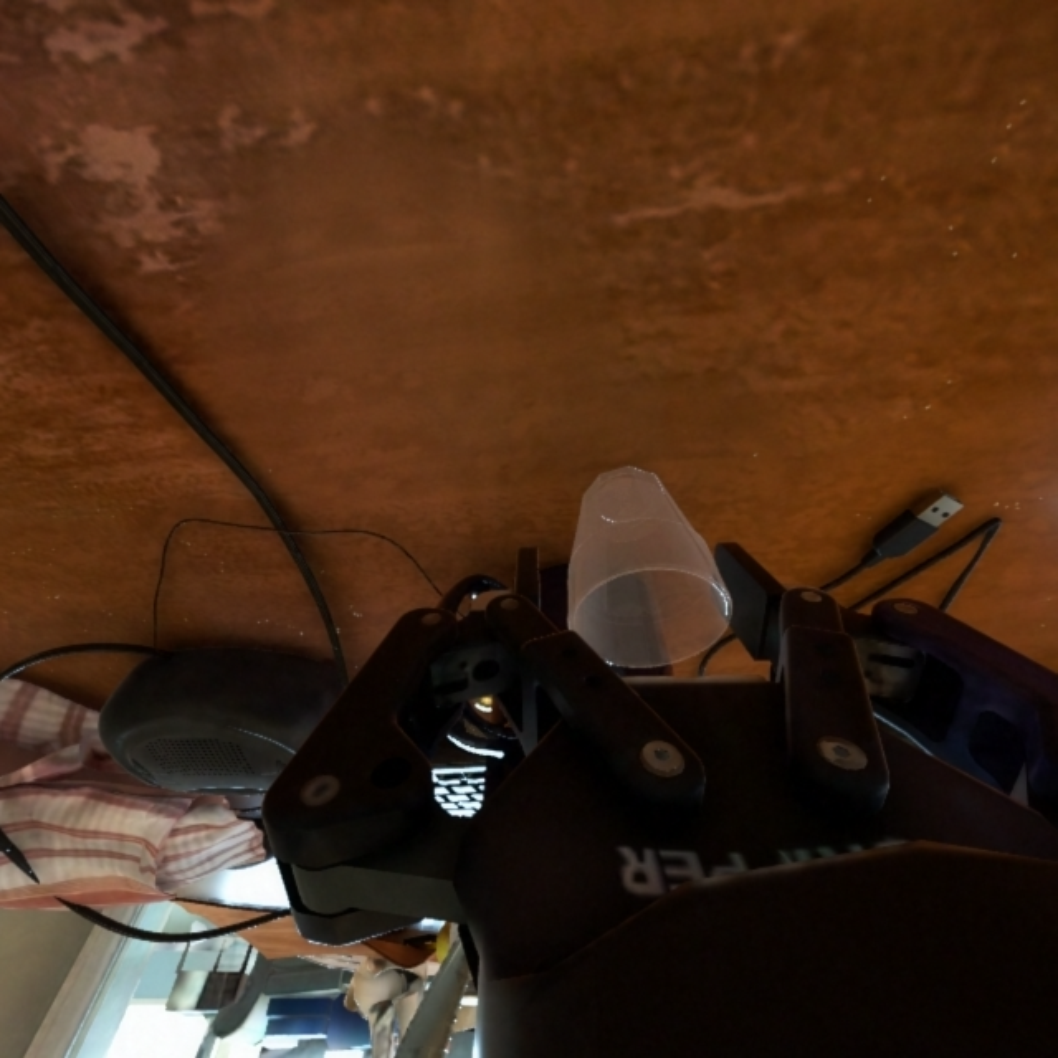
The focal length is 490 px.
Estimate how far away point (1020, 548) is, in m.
0.22
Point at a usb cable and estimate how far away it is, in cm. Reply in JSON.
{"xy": [885, 543], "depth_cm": 20.5}
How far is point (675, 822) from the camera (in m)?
0.07
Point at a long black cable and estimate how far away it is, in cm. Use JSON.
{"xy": [88, 305], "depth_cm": 14.8}
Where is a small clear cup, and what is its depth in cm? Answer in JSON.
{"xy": [629, 567], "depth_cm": 13.8}
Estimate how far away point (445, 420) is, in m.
0.18
